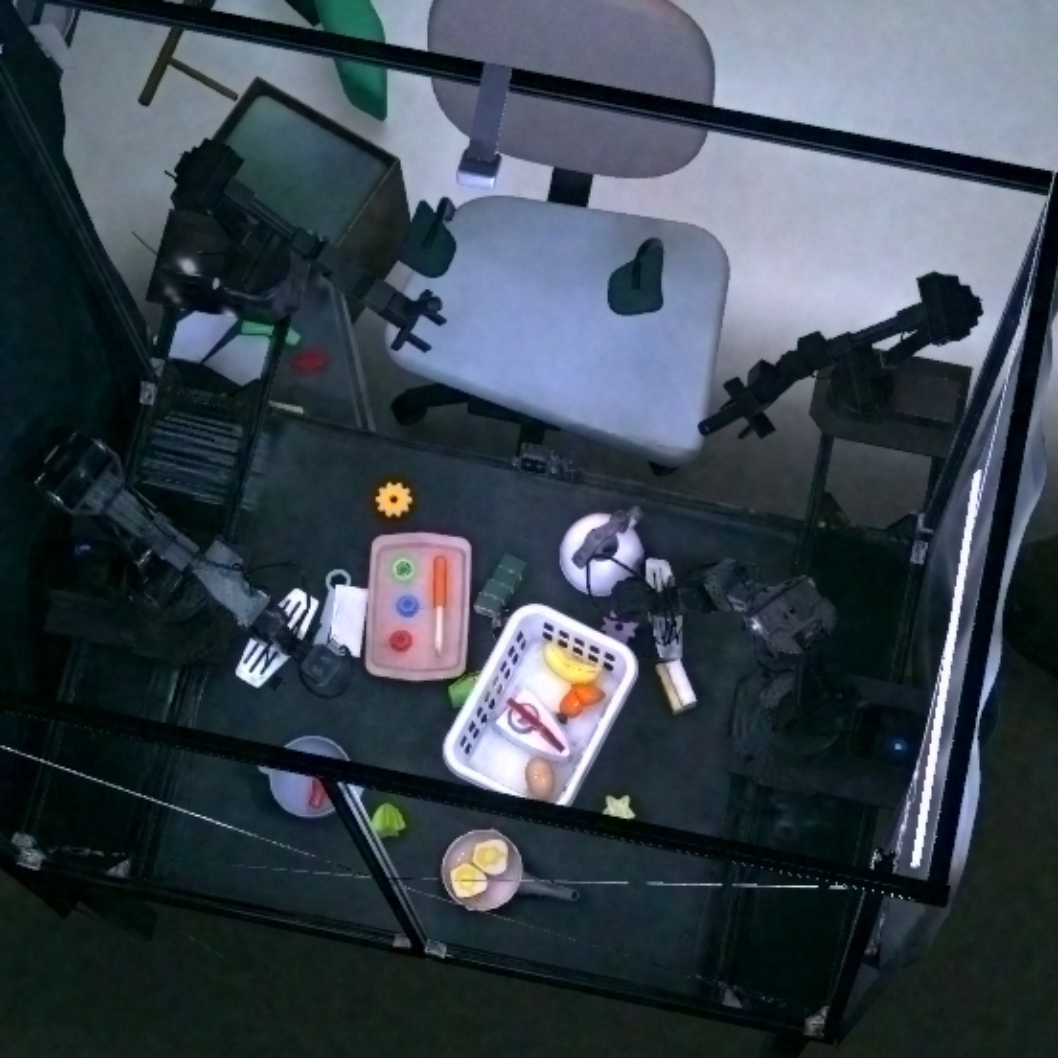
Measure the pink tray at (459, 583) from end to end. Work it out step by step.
True size ≈ 22.6 cm
Edges: (415, 680), (421, 533)
Apparent size = √((421 - 415)² + (680 - 533)²) = 147 px
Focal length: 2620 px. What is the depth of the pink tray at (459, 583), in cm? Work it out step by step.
Distance = focal length · true size / apparent size = 2620 · 22.6 / 147 = 402.8 cm
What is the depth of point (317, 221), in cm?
454.5
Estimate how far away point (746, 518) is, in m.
3.961
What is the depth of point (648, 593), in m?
3.774
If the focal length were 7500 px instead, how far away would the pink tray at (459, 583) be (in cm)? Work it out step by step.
Distance = focal length · true size / apparent size = 7500 · 22.6 / 147 = 1153.1 cm
